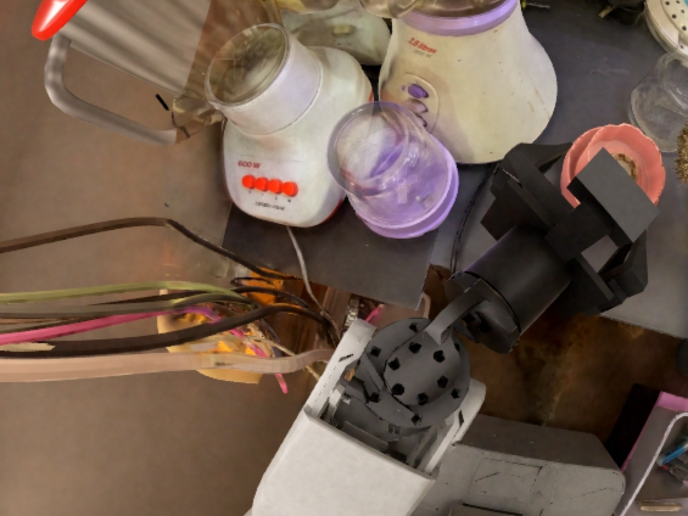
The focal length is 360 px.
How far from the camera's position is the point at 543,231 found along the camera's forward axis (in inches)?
8.02

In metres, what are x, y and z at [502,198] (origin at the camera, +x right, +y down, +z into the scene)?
(0.107, -0.039, 0.224)

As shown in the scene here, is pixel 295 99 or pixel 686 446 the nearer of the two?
pixel 295 99

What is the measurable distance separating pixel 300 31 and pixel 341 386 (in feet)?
1.385

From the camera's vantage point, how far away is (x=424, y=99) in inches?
12.30

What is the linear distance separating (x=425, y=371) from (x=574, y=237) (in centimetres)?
10.5

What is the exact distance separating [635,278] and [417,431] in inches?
7.40

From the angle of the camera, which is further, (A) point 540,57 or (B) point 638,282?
(A) point 540,57

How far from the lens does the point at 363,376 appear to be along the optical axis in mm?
185

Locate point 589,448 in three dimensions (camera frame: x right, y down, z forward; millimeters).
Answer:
(493, 394, 539)

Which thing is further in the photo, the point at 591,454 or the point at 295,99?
the point at 591,454

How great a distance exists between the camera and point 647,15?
0.877 feet

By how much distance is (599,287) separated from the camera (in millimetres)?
183

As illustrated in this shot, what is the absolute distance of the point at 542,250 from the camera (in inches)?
7.79

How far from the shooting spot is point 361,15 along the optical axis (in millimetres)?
379

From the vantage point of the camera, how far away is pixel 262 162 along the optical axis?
378 millimetres

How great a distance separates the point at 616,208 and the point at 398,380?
0.442ft

